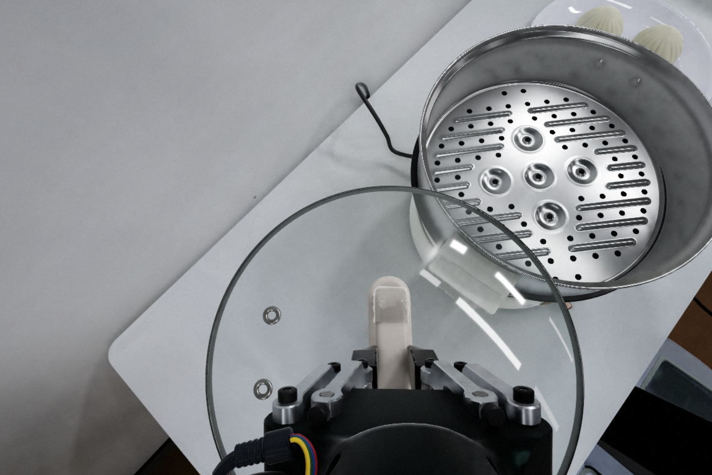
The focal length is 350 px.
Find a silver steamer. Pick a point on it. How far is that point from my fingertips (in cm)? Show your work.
Where the fingertips would meet: pixel (391, 349), depth ~ 23.0 cm
Silver steamer: pixel (507, 64), depth ~ 42.9 cm
Forward = object depth - fingertip depth = 42.9 - 23.0 = 19.9 cm
Right of the fingertips ~ 15.8 cm
Down from the fingertips ~ -29.1 cm
Straight-line distance = sqrt(forward**2 + right**2 + down**2) = sqrt(19.9**2 + 15.8**2 + (-29.1)**2) = 38.6 cm
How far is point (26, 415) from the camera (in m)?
0.51
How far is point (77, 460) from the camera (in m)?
0.72
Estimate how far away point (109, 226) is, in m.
0.40
